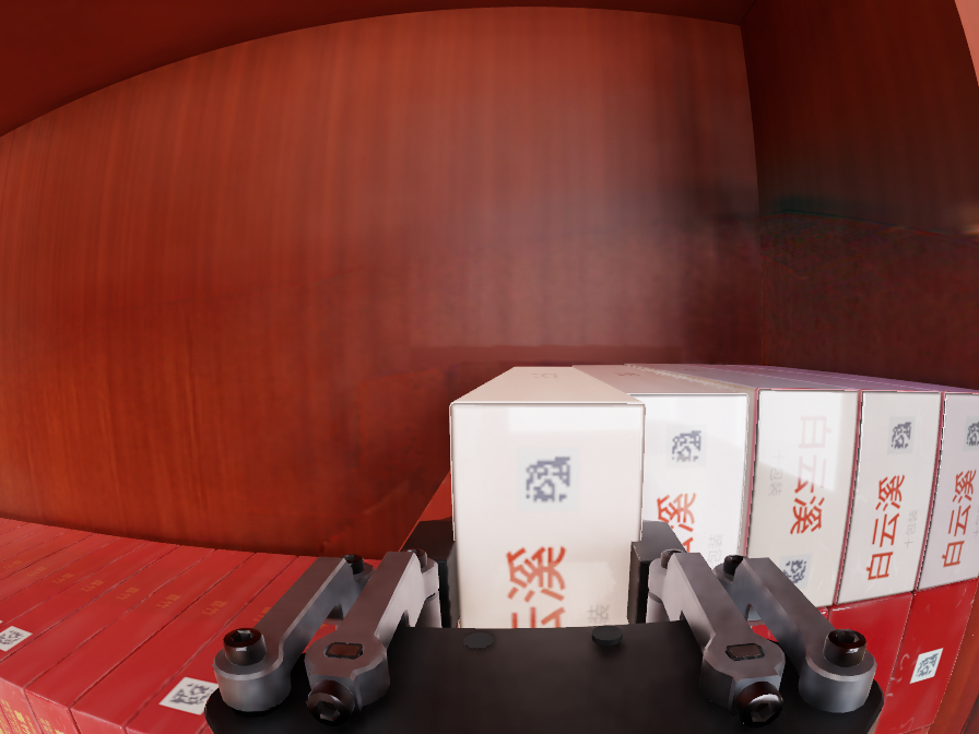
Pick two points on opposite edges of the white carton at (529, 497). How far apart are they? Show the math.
Physical span ≈ 4.5 cm
Opposite edges: (452, 497), (643, 497)
Span in the image = 643 − 452 = 191 px
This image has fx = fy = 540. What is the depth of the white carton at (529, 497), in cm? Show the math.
Distance from the camera = focal length × physical span ÷ span in the image = 540 × 4.5 ÷ 191 = 12.7 cm
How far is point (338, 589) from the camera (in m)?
0.087
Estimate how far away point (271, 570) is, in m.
0.437
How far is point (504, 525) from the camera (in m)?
0.124
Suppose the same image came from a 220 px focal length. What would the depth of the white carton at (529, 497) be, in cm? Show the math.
Distance from the camera = focal length × physical span ÷ span in the image = 220 × 4.5 ÷ 191 = 5.2 cm
